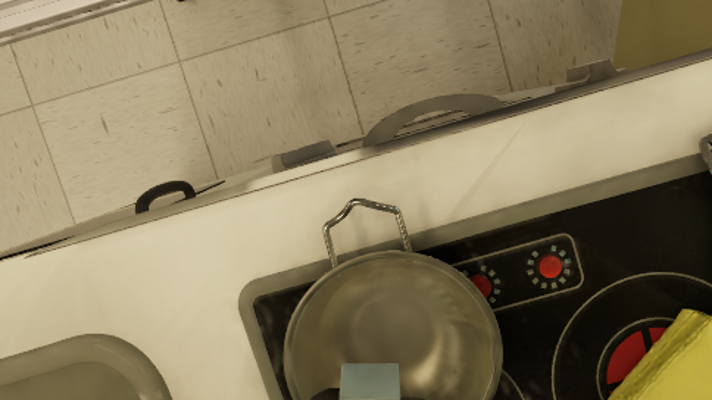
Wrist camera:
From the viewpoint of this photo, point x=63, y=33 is 88 cm away.
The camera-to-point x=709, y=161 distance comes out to 20 cm.
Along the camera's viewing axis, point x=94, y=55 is 89 cm out.
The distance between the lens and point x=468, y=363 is 23 cm.
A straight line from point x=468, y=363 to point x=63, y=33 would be 99 cm long.
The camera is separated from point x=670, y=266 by 23 cm.
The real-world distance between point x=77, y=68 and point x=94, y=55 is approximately 4 cm.
